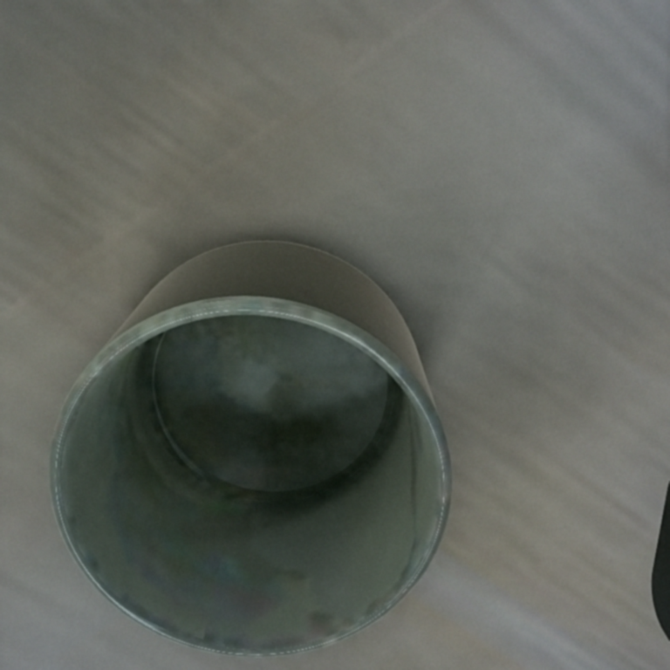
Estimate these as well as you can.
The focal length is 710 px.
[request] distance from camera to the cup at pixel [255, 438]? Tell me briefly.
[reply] Maybe 13.8 centimetres.
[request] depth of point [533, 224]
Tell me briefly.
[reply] About 13.2 centimetres.
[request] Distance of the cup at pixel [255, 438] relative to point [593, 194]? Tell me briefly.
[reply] approx 7.9 centimetres
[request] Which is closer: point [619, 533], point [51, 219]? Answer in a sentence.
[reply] That would be point [51, 219].
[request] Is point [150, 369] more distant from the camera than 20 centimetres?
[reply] No
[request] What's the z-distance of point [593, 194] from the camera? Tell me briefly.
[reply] 13.0 centimetres, roughly.
